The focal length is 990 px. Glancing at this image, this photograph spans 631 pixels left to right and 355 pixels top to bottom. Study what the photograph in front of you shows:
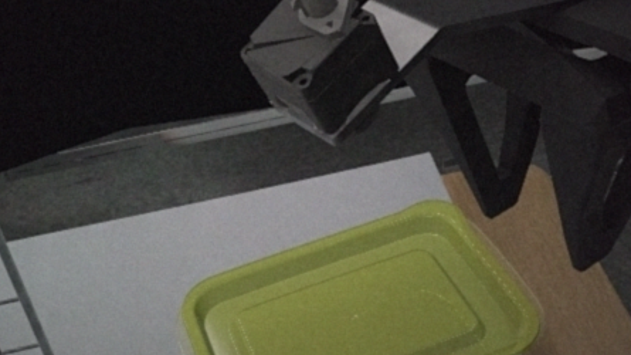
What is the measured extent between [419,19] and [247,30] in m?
1.13

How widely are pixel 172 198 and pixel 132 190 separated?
3.20 inches

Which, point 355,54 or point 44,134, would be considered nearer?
point 355,54

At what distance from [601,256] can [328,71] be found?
0.473 ft

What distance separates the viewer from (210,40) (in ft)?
4.42

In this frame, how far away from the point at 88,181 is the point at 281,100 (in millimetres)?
1558

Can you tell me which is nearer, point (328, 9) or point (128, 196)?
point (328, 9)

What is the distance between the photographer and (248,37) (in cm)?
136.1

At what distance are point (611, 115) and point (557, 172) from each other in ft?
0.11

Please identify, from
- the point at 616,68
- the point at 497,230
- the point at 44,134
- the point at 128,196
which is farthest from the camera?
the point at 128,196

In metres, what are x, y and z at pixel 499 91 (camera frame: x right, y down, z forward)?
(0.331, -0.155, 1.791)

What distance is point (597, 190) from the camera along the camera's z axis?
0.923 feet

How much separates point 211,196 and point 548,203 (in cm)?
110.0

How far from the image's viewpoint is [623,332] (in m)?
0.52

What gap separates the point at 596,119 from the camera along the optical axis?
25.3 cm

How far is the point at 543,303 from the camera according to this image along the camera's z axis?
1.795ft

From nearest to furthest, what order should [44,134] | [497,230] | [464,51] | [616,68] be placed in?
[616,68], [464,51], [497,230], [44,134]

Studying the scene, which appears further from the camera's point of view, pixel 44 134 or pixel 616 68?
pixel 44 134

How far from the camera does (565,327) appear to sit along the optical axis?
1.745ft

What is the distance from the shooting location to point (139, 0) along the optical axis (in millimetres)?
1298

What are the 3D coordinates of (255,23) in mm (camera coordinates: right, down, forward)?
(-82, -212, 1353)

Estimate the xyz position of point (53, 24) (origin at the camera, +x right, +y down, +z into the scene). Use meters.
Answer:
(-0.354, -0.206, 1.312)

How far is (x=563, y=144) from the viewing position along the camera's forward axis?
26.7 cm
